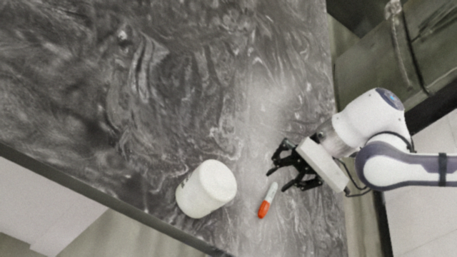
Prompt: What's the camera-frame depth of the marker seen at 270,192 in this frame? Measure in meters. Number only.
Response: 1.37

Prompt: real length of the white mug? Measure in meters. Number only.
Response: 0.14

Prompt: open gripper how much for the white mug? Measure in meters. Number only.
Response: 0.09

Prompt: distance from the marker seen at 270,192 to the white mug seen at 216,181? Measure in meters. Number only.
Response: 0.28

